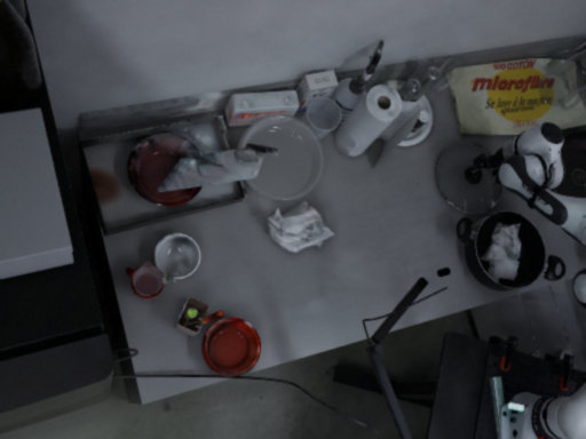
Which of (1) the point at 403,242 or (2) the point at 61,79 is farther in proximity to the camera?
(1) the point at 403,242

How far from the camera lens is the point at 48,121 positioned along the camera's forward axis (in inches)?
46.67

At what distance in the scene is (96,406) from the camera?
2.68 meters

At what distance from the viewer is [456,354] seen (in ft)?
6.72

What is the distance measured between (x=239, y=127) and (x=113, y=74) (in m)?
0.49

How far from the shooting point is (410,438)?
1.61 metres

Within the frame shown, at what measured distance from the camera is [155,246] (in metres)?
1.96

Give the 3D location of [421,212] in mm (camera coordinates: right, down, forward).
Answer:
(411, -24, 2208)

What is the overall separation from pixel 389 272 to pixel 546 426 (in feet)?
2.01

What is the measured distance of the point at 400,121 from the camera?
82.85 inches

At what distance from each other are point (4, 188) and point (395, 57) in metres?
1.43

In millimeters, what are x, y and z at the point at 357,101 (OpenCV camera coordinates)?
(194, -356, 2080)

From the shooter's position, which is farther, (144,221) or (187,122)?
(187,122)

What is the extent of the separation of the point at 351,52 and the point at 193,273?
2.578ft

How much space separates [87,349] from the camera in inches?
42.90

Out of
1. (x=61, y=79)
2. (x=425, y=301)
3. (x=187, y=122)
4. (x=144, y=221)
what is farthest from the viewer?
(x=425, y=301)

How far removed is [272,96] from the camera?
203.0 cm
